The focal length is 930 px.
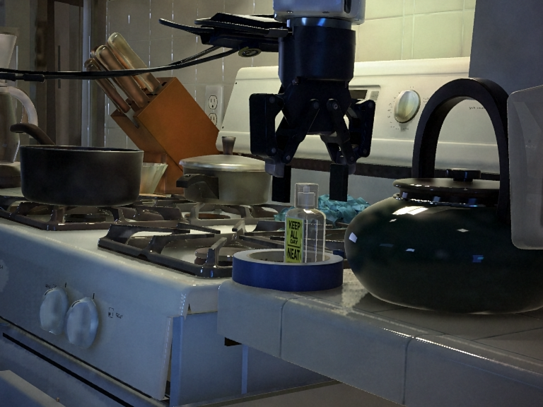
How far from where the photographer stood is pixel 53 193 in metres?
1.347

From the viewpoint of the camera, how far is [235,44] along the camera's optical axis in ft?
3.109

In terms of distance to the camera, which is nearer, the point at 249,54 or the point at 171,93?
the point at 249,54

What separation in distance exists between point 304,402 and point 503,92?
369mm

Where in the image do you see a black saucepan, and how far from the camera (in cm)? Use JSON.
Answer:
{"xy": [80, 166], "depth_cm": 134.0}

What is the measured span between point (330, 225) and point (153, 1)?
1175 mm

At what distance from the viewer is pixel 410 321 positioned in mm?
763

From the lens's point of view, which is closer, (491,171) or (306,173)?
(491,171)

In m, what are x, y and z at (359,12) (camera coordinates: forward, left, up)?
(0.883, -0.084, 0.182)

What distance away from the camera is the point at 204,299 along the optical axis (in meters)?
0.902

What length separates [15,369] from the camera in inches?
47.94

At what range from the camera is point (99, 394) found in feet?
3.350

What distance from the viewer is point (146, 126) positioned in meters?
1.756

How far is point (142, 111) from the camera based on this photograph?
5.733ft

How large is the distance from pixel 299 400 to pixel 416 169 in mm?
262

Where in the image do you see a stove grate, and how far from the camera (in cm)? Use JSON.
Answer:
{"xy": [124, 235], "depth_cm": 115.2}

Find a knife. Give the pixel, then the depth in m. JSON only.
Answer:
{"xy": [133, 91], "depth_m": 1.735}

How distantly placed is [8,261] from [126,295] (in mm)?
329

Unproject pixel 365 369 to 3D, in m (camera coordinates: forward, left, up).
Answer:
(0.736, -0.074, -0.131)

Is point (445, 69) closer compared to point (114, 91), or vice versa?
point (445, 69)
